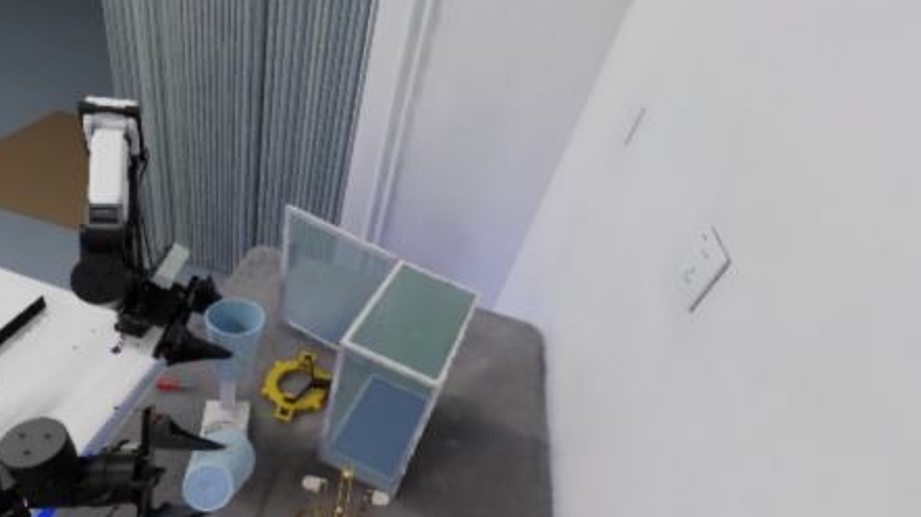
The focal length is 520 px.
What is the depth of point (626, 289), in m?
0.909
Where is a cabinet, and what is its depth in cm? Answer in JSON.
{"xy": [423, 318], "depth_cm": 78.6}
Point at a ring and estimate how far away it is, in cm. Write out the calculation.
Position in the image: (323, 387)
Edge pixels: (269, 396), (325, 373)
Size in pixels = √((325 − 269)² + (396 − 373)²) = 61 px
Real size ≈ 11.9 cm
Distance = focal length × real size ÷ size in pixels = 520 × 11.9 ÷ 61 = 101.4 cm
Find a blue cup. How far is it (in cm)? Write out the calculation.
Position in the image: (246, 318)
Edge pixels: (235, 298), (235, 379)
Size in pixels = 379 − 298 = 81 px
Real size ≈ 12.1 cm
Distance = focal length × real size ÷ size in pixels = 520 × 12.1 ÷ 81 = 77.7 cm
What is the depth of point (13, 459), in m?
0.523
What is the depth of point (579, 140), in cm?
154.7
